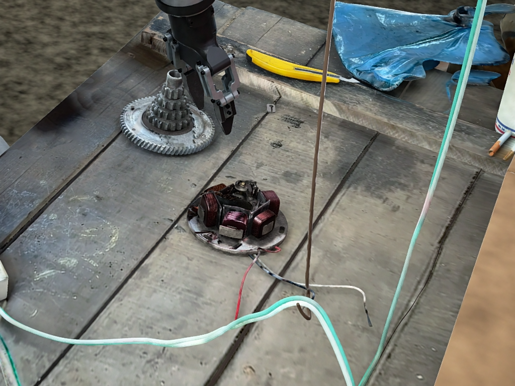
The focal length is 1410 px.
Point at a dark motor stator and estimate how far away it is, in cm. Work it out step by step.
Location: (254, 224)
Opposite edges: (189, 228), (280, 211)
Size in the image = √((280 - 189)² + (228 - 211)²) = 93 px
Physical size ≈ 11.0 cm
Distance = focal length · physical size / size in the image = 1410 · 11.0 / 93 = 166.8 cm
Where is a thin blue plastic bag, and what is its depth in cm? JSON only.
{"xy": [375, 58], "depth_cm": 198.8}
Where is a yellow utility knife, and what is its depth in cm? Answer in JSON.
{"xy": [268, 62], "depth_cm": 191.0}
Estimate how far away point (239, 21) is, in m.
2.063
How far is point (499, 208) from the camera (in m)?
0.865
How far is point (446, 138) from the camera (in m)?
1.242
